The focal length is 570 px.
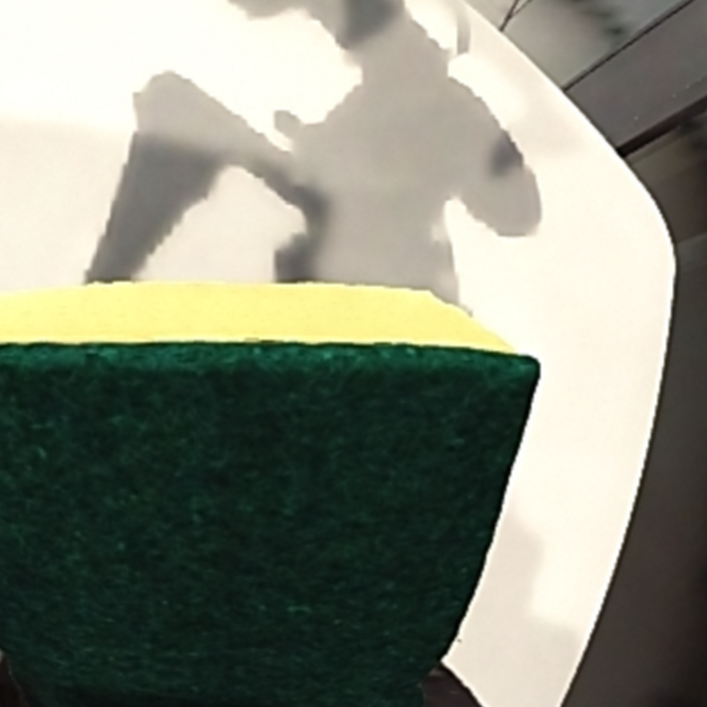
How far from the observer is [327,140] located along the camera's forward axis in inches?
9.18

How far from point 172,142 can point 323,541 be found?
182mm

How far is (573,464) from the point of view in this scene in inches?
10.39

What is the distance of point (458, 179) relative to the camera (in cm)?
26.9

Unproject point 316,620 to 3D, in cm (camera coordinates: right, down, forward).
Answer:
(-0.4, 3.2, 6.3)

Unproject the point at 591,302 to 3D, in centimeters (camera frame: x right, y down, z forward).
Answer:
(13.5, -3.0, 30.2)

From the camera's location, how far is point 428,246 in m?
0.246

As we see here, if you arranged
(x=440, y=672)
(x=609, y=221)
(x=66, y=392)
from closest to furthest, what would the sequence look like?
(x=66, y=392)
(x=440, y=672)
(x=609, y=221)

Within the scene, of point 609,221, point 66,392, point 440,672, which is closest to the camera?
point 66,392

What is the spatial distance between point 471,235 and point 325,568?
0.226 meters

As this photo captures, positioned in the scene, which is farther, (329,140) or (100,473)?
(329,140)

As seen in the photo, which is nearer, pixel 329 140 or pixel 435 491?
pixel 435 491

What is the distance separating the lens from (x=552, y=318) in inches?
11.00

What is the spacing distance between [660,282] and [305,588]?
380 millimetres

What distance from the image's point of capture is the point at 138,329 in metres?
0.056

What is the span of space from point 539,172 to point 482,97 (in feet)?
0.173

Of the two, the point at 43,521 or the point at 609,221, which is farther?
the point at 609,221

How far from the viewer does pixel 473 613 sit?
0.215m

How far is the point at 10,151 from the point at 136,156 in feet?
0.152

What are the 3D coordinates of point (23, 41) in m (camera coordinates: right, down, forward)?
(-0.123, -0.130, 0.175)

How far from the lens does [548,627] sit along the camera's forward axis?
235 millimetres

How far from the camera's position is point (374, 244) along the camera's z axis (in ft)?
0.757

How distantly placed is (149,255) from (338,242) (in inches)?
2.97
